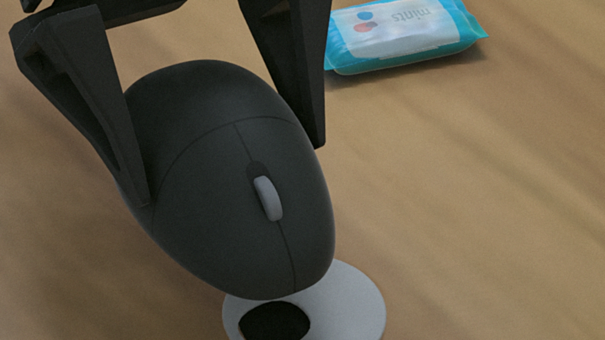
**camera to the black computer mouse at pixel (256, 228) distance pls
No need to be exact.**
approximately 52 centimeters

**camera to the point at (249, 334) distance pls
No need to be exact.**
approximately 59 centimeters

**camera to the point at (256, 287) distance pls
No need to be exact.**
approximately 52 centimeters

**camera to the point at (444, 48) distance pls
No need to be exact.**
approximately 73 centimeters

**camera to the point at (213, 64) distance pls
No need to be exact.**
approximately 56 centimeters

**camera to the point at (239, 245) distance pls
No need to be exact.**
approximately 52 centimeters

